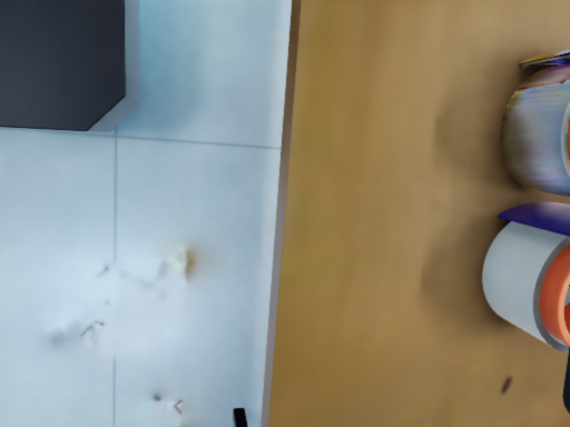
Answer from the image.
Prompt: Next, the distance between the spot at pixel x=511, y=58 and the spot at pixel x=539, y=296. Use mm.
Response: 151 millimetres

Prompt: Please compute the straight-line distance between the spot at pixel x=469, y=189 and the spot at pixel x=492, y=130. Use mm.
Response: 41 millimetres

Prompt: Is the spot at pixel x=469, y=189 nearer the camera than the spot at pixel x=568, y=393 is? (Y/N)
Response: N

